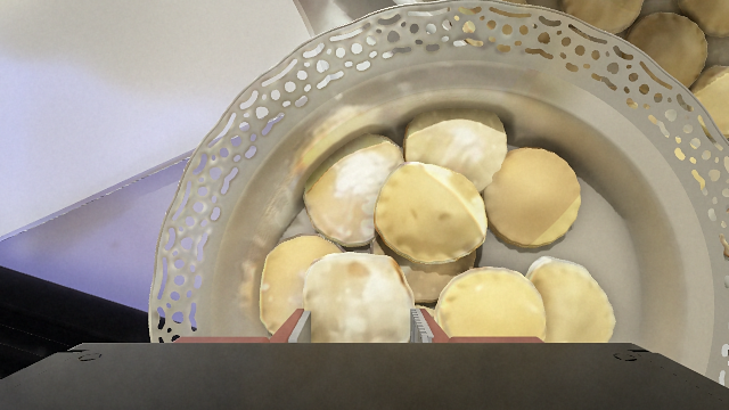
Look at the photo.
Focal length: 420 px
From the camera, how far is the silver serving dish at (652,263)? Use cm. 21.3 cm from the camera.
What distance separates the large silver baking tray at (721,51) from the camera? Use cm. 29.3 cm or so.
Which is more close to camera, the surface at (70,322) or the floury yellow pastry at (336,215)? Pretty sure it's the floury yellow pastry at (336,215).
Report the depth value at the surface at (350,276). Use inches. Looks like 7.3 in.
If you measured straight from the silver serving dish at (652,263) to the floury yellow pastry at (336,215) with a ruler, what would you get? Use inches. Roughly 6.3 in in a straight line.
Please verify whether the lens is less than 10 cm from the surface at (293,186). no
